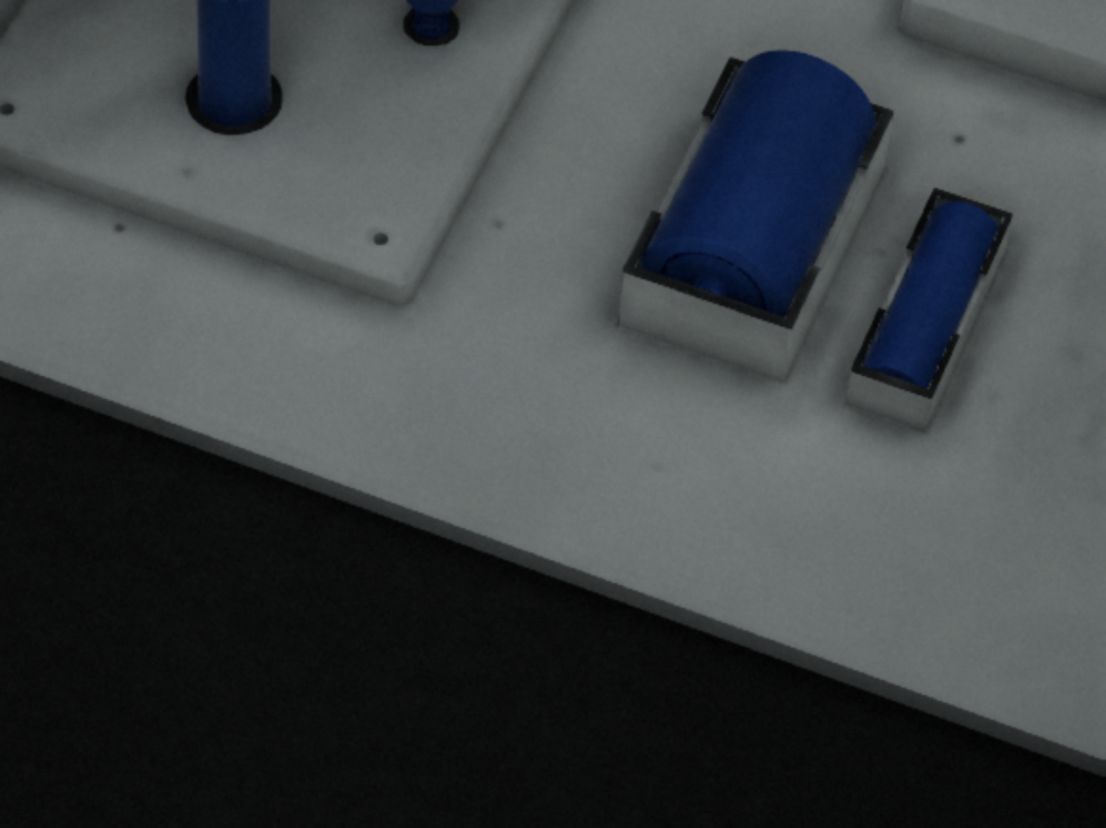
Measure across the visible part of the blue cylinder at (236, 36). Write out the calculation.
True size ≈ 1.6 cm
Endpoints: (197, 37), (269, 36)
Apparent size = √((269 - 197)² + (37 - 36)²) = 72 px
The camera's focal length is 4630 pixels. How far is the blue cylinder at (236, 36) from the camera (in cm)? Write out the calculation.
Distance = focal length · true size / apparent size = 4630 · 1.6 / 72 = 102.9 cm
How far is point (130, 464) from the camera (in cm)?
98.5
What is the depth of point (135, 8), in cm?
104.9
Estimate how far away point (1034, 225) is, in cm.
102.4
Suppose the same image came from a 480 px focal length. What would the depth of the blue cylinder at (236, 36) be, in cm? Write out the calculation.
Distance = focal length · true size / apparent size = 480 · 1.6 / 72 = 10.7 cm
